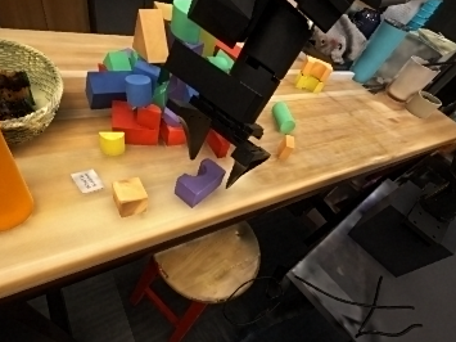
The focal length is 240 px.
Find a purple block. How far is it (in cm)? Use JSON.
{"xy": [188, 190], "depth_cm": 35.7}
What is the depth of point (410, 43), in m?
0.844
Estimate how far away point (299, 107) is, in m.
0.664
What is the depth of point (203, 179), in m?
0.369
